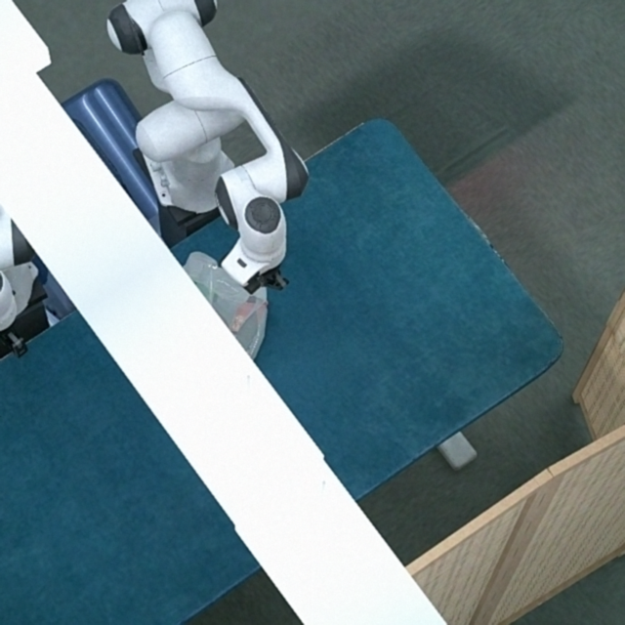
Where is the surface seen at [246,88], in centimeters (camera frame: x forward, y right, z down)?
(396.0, -12.6, -42.9)

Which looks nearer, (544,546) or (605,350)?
(544,546)

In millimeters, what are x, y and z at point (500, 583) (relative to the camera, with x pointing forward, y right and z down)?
(4255, 387, 558)

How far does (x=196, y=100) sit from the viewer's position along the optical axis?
12.904 feet

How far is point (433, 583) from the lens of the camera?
12.157ft

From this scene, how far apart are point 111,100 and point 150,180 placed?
1.738ft

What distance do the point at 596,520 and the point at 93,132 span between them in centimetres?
161.2

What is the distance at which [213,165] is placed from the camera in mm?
4445

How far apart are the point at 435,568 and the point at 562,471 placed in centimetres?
29.8

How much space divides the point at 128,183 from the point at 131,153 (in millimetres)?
74

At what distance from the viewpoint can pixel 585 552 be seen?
15.587ft

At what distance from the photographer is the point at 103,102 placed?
5.090 meters

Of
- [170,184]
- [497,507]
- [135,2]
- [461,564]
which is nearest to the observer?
[497,507]

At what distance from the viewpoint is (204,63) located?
154.64 inches

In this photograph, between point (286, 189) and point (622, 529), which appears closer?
point (286, 189)

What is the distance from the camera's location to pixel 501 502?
134.54 inches

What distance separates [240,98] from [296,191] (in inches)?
8.20

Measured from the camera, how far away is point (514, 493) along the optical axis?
11.231ft

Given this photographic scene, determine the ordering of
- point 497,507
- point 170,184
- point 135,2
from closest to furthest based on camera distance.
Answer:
point 497,507 < point 135,2 < point 170,184

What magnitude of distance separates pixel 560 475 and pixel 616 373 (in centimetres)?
138.6

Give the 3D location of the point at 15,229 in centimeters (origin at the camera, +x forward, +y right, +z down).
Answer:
(396.5, -57.0, -16.0)

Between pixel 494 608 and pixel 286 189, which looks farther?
pixel 494 608

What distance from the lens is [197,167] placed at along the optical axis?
441.4cm
